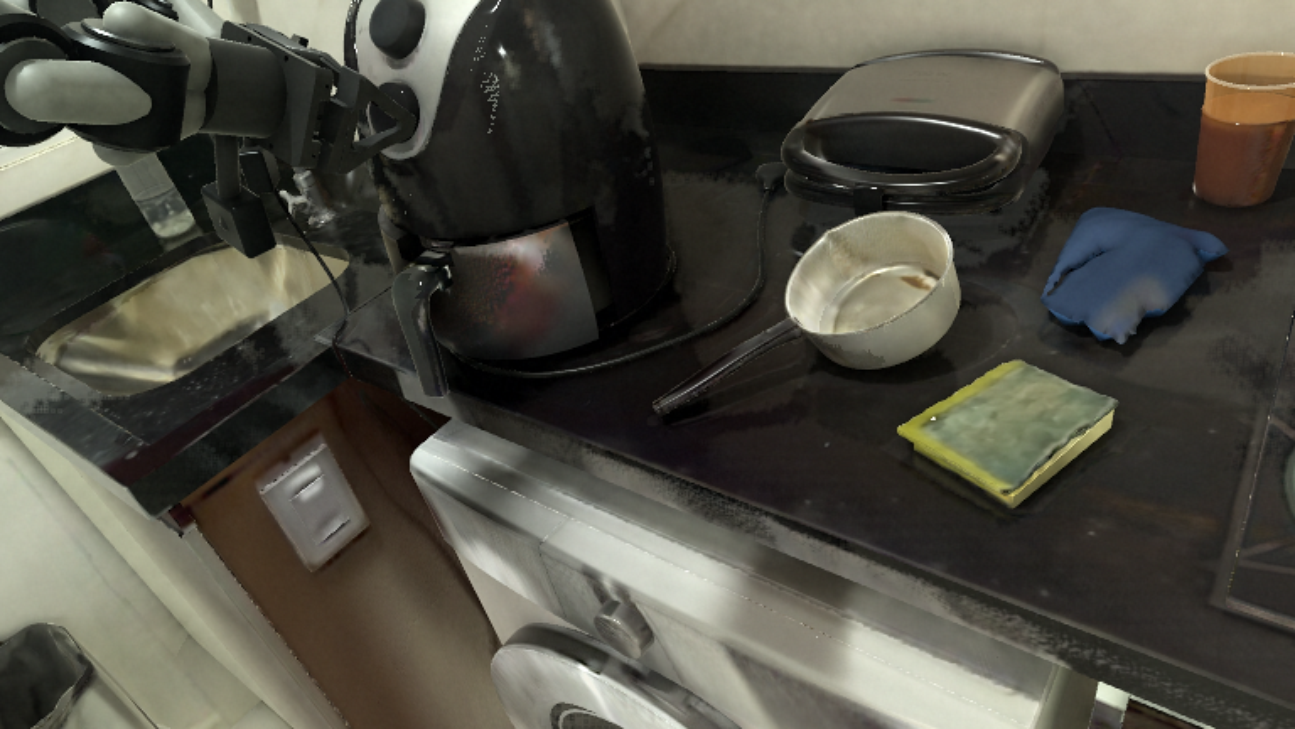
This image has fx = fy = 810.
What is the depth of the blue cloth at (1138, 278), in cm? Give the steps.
True size ~ 9.6 cm
Opposite edges: (1064, 245), (1178, 297)
Apparent size = sqrt((1178 - 1064)**2 + (297 - 245)**2) = 125 px
Distance = focal length * true size / apparent size = 810 * 9.6 / 125 = 62.2 cm
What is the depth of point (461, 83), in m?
0.600
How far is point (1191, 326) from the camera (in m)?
0.601
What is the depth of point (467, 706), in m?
1.141
